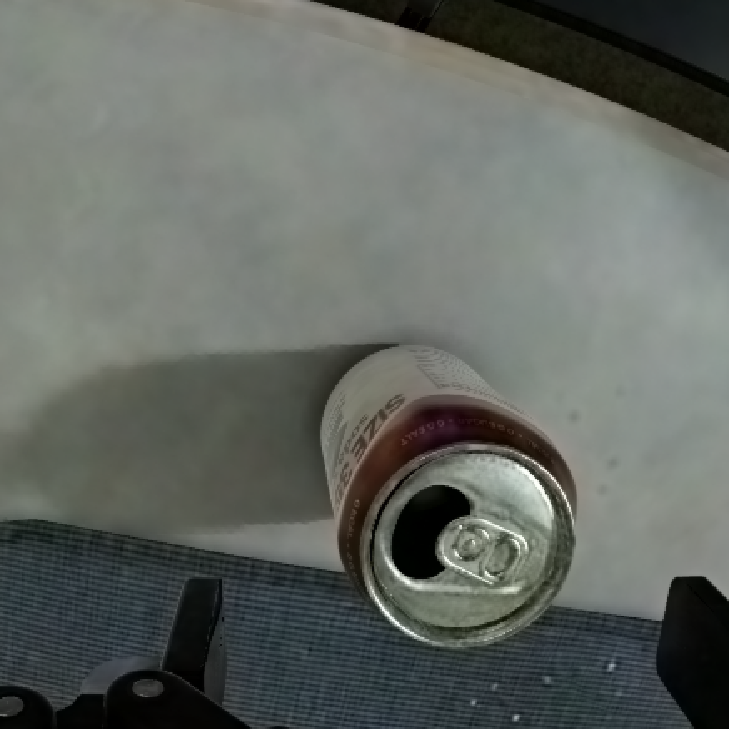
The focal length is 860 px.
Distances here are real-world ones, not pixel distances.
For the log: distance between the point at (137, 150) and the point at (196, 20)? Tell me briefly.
Looks like 53 millimetres.
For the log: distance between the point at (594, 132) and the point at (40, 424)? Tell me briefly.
Looks like 240 millimetres.
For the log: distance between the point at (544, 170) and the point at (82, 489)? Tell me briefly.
Looks like 215 millimetres.
